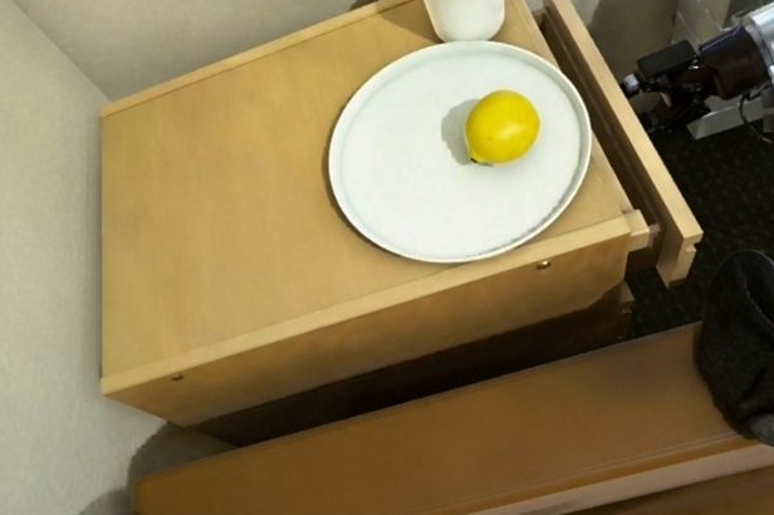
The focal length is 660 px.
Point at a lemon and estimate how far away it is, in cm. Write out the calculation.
Position in the image: (512, 128)
Endpoints: (463, 134), (538, 118)
Span in the image = √((538 − 463)² + (134 − 118)²) = 77 px
Real span ≈ 7.1 cm
Depth = focal length × real span ÷ span in the image = 660 × 7.1 ÷ 77 = 60.9 cm
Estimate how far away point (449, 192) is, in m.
0.67
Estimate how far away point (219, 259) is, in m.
0.72
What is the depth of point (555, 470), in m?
0.56
